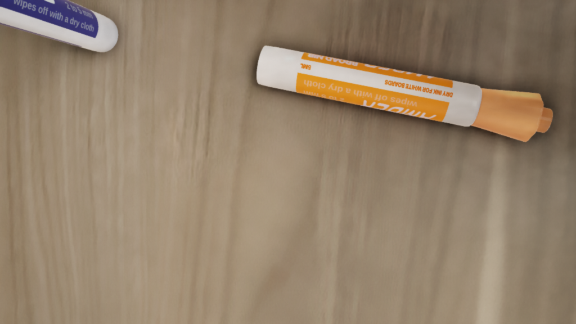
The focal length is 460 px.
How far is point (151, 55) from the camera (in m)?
0.222
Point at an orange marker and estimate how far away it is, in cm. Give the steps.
Pixel: (425, 94)
Endpoints: (257, 63), (479, 107)
Size in pixels = √((479 - 257)² + (107 - 63)²) = 226 px
Physical size ≈ 9.2 cm
Distance = focal length · physical size / size in pixels = 460 · 9.2 / 226 = 18.7 cm
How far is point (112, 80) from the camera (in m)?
0.226
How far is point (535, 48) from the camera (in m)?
0.194
